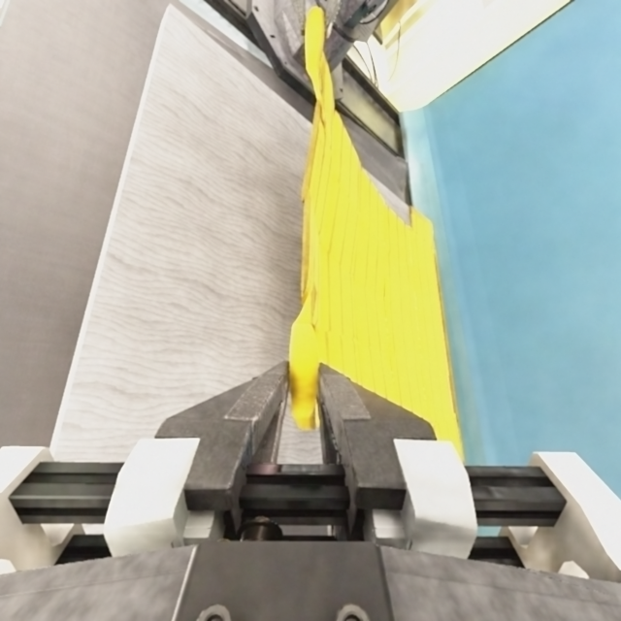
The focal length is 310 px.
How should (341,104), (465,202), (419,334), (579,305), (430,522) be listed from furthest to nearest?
(465,202) → (341,104) → (579,305) → (419,334) → (430,522)

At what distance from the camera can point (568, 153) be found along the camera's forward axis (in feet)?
1.884

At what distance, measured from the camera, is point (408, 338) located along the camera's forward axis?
423 mm

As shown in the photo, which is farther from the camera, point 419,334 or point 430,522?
point 419,334

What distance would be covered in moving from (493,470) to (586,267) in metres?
0.619

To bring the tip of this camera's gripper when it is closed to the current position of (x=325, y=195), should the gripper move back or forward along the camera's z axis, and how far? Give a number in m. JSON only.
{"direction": "forward", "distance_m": 0.115}

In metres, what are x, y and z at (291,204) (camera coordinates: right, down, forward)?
(-0.020, -0.111, 0.330)

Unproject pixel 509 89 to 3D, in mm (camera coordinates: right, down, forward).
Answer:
(425, -471, 671)

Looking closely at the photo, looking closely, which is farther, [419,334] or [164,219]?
[419,334]

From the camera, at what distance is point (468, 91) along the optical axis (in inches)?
29.17

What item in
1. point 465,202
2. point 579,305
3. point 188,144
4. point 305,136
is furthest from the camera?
point 465,202

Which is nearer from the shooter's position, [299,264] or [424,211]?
[299,264]

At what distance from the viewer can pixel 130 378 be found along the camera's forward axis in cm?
19.0

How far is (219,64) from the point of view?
0.305 m

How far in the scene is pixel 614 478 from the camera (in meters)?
0.461

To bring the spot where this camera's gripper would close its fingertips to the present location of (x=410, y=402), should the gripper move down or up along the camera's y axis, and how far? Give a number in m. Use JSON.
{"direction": "down", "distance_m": 0.083}

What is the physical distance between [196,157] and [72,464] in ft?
0.813

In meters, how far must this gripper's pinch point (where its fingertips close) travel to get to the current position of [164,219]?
0.155

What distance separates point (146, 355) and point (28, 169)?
8.12 inches

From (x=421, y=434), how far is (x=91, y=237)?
0.319 meters

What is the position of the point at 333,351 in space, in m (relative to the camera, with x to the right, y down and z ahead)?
(0.019, 0.035, 0.266)

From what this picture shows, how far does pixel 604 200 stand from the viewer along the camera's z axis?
1.721 ft

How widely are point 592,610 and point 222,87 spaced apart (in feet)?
1.259

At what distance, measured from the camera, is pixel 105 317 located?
189 mm

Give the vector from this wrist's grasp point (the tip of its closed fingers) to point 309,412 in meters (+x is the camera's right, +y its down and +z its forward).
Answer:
(0.003, 0.020, -0.011)

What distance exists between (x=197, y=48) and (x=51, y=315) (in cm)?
26.9

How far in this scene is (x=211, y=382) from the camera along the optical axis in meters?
0.224
